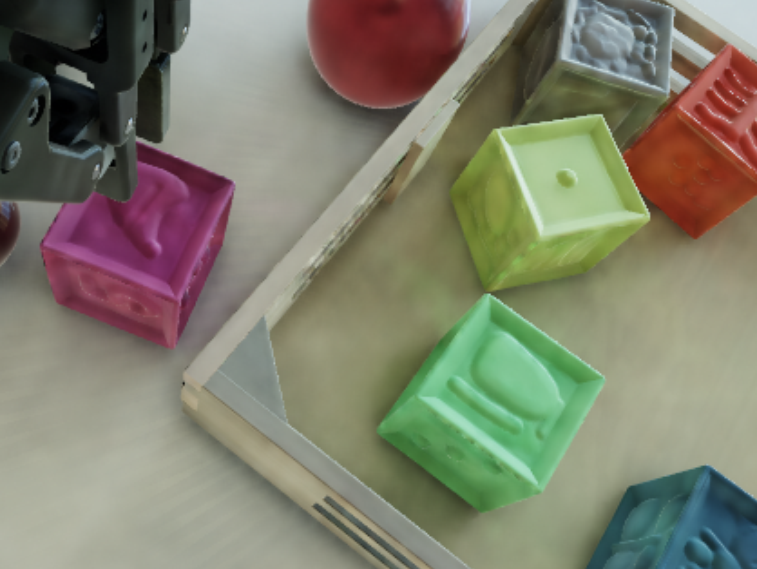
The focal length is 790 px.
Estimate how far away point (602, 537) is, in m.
0.325
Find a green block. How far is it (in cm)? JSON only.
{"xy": [488, 439], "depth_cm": 27.8}
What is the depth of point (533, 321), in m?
0.359
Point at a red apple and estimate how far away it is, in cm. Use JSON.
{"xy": [412, 35], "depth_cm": 33.9}
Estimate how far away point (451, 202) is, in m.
0.377
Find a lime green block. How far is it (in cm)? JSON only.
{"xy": [565, 216], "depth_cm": 32.4}
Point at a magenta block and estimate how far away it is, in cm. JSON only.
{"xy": [163, 225], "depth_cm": 29.8}
